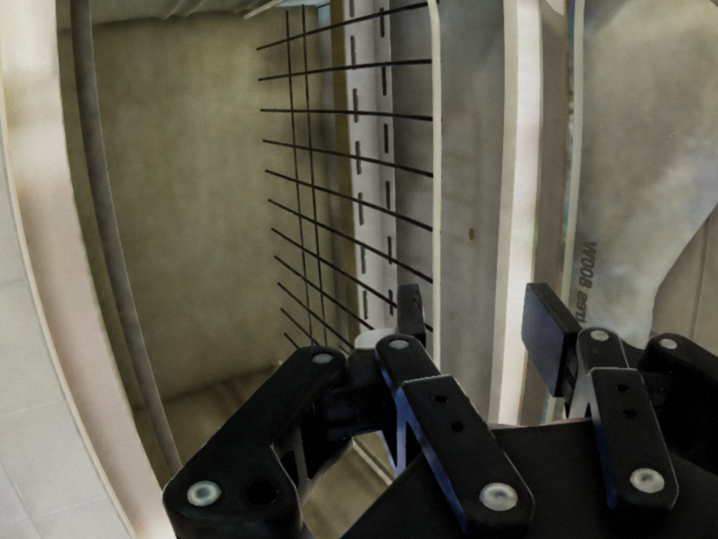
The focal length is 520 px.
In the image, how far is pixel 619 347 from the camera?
11.5cm

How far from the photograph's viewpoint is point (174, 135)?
1.005ft

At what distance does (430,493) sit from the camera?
0.263 feet

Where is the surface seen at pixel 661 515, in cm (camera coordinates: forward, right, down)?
(6.4, 4.7, 3.8)

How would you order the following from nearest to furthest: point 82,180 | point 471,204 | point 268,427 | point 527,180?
point 268,427 < point 527,180 < point 471,204 < point 82,180

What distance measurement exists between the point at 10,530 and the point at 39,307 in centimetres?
44.3

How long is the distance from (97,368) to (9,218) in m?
0.299

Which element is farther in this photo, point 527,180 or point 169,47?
point 169,47

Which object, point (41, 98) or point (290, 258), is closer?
point (41, 98)

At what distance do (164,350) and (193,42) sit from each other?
20.8cm

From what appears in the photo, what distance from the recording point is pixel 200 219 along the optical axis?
331 mm

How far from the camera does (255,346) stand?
0.380 metres

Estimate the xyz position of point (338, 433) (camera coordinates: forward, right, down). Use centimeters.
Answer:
(12.0, -0.5, 3.9)

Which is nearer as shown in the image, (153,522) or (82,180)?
(153,522)

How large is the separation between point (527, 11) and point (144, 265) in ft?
0.886

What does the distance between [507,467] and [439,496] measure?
0.041 feet

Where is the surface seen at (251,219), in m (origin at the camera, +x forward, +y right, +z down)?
(0.350, -0.074, -0.034)

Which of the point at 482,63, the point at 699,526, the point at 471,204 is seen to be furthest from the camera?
the point at 471,204

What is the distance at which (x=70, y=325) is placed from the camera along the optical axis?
124 mm

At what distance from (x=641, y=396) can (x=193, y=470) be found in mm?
87

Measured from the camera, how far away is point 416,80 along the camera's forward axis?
0.829 feet

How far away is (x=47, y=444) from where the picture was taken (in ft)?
1.275

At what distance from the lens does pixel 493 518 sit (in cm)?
6.6
